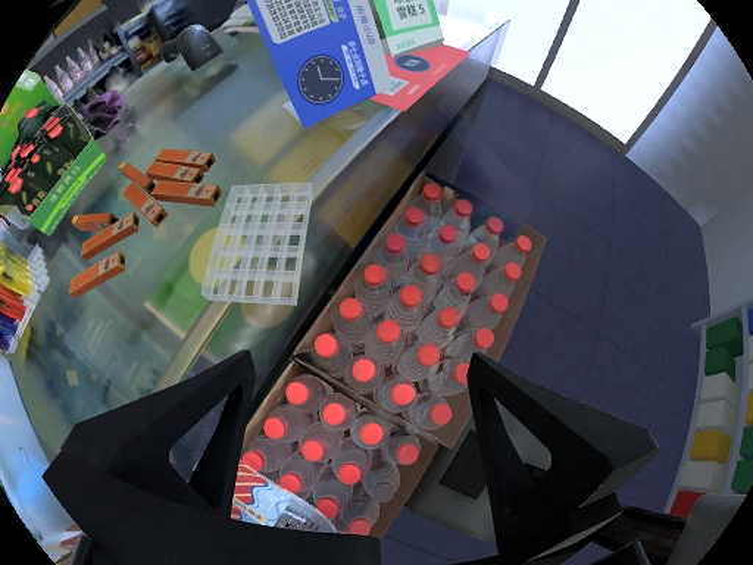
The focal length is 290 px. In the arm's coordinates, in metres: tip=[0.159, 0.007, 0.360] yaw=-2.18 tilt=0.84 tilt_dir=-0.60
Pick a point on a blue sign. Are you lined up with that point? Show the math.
Blue sign: at (327, 38)
Where the gripper would land if lowered vertically: (363, 387)
Error right in the picture ≈ -0.043 m
Error up in the picture ≈ 0.288 m
Picture right, in the arm's axes = (cos(yaw), sin(yaw)) = (cos(-2.18), sin(-2.18)) = (-0.572, -0.820)
Picture up, in the arm's axes = (-sin(yaw), cos(yaw)) = (0.820, -0.572)
Move = error right × picture right + error up × picture up = -0.043 × (-0.572, -0.820) + 0.288 × (0.820, -0.572) = (0.261, -0.129) m
New position = tip + move = (0.159, 0.007) + (0.261, -0.129) = (0.420, -0.122) m
Length of the move = √(0.261² + (-0.129)²) = 0.291 m
Lined up (within 0.02 m)? 0.291 ≥ 0.02, so no
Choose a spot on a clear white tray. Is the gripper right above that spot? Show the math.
Clear white tray: at (261, 206)
Where the gripper would land if lowered vertically: (363, 387)
Error right in the picture ≈ -0.084 m
Error up in the picture ≈ 0.126 m
Picture right, in the arm's axes = (cos(yaw), sin(yaw)) = (cos(-2.18), sin(-2.18)) = (-0.572, -0.820)
Picture up, in the arm's axes = (-sin(yaw), cos(yaw)) = (0.820, -0.572)
Move = error right × picture right + error up × picture up = -0.084 × (-0.572, -0.820) + 0.126 × (0.820, -0.572) = (0.151, -0.003) m
New position = tip + move = (0.159, 0.007) + (0.151, -0.003) = (0.310, 0.004) m
Length of the move = √(0.151² + (-0.003)²) = 0.151 m
Lined up (within 0.02 m)? 0.151 ≥ 0.02, so no
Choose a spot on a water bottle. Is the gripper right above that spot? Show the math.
Water bottle: at (399, 399)
Where the gripper would land if lowered vertically: (363, 387)
Error right in the picture ≈ 0.048 m
Error up in the picture ≈ -0.018 m
Picture right, in the arm's axes = (cos(yaw), sin(yaw)) = (cos(-2.18), sin(-2.18)) = (-0.572, -0.820)
Picture up, in the arm's axes = (-sin(yaw), cos(yaw)) = (0.820, -0.572)
Move = error right × picture right + error up × picture up = 0.048 × (-0.572, -0.820) + (-0.018) × (0.820, -0.572) = (-0.042, -0.029) m
New position = tip + move = (0.159, 0.007) + (-0.042, -0.029) = (0.117, -0.022) m
Length of the move = √((-0.042)² + (-0.029)²) = 0.051 m
Lined up (within 0.02 m)? 0.051 ≥ 0.02, so no
